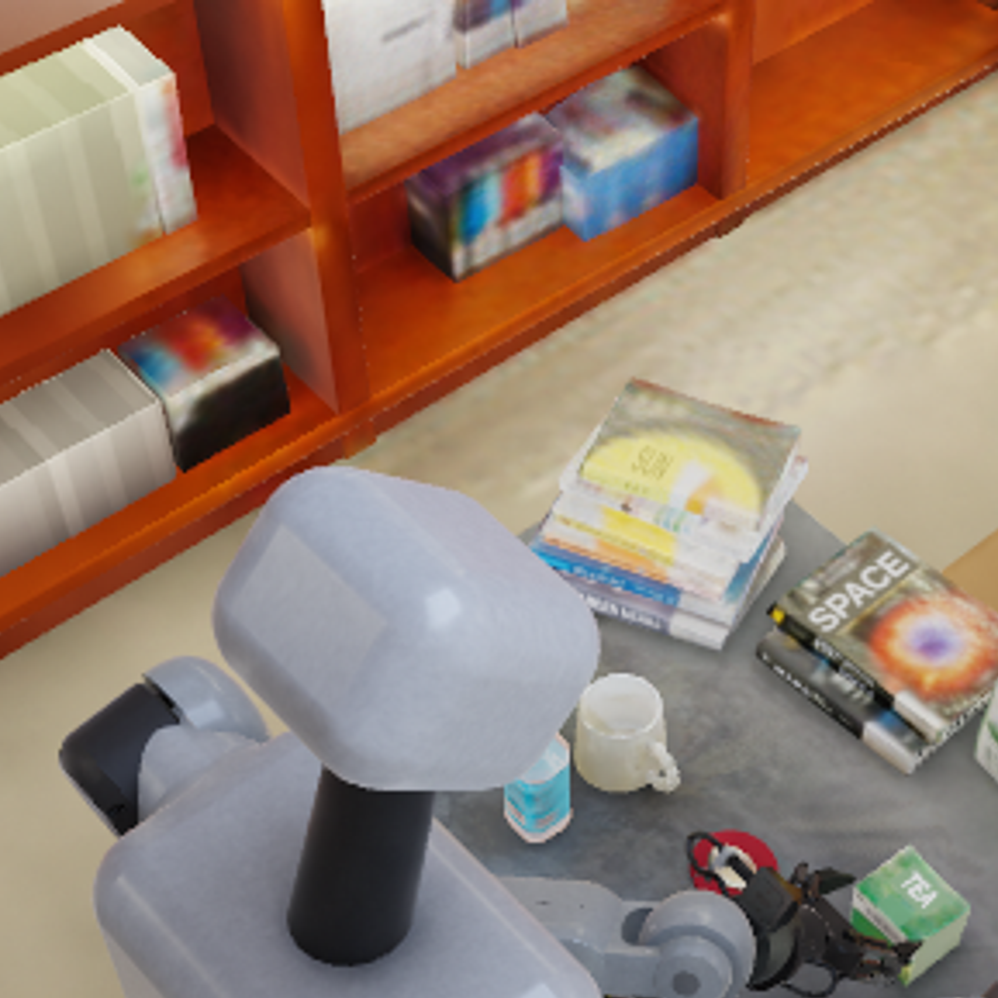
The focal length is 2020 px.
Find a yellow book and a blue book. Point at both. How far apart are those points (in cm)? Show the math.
Yellow book: at (668, 467), depth ≈ 214.8 cm
Blue book: at (568, 561), depth ≈ 215.7 cm
Difference across the image ≈ 14.6 cm
Depth difference = 215.7 − 214.8 = 0.9 cm
Total distance = √(difference across the image² + depth difference²) = √(14.6² + 0.9²) = 14.6 cm
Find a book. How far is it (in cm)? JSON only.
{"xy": [927, 633], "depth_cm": 210.1}
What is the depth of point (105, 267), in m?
2.812
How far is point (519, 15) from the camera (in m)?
3.133
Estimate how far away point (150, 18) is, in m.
2.829
